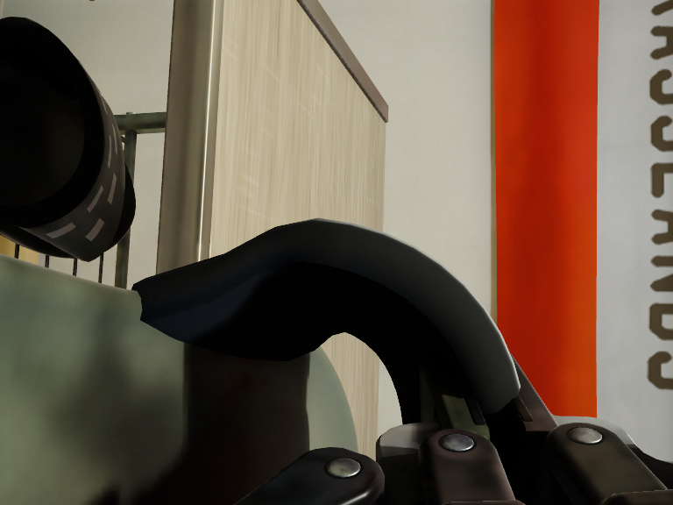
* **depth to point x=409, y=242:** 40.0 in.
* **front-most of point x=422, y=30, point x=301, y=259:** Point x=301, y=259.
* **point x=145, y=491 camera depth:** 6.0 in.
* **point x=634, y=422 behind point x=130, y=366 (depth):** 29.7 in.
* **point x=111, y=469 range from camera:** 5.5 in.
